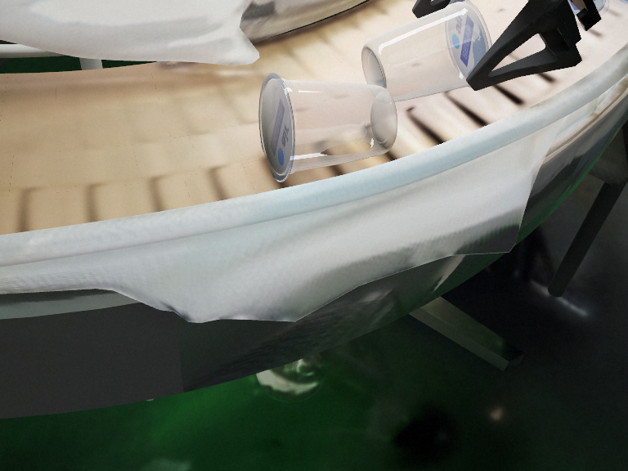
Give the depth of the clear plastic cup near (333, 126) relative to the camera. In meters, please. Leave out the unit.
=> 0.531
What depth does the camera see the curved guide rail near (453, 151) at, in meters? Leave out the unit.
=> 0.518
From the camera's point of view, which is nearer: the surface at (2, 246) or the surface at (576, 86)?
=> surface at (2, 246)
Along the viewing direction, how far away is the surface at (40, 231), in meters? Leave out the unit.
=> 0.449
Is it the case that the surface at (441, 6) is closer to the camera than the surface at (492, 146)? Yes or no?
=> no
